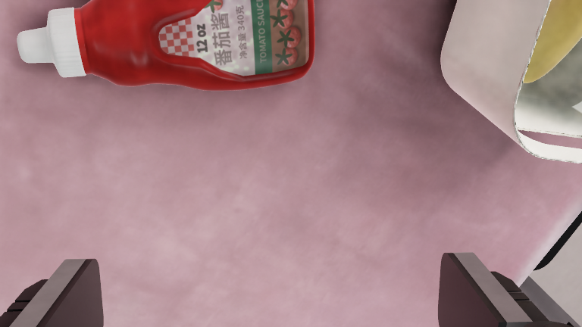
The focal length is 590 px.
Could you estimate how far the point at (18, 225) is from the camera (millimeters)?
414 millimeters.

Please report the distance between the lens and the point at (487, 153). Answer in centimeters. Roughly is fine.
Close to 49 centimeters.

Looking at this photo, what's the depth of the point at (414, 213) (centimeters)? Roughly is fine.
50 centimeters, roughly.

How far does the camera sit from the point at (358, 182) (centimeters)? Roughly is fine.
Its depth is about 47 centimeters.

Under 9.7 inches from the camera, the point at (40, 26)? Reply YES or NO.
NO.

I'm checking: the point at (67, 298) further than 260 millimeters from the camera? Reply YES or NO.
NO.

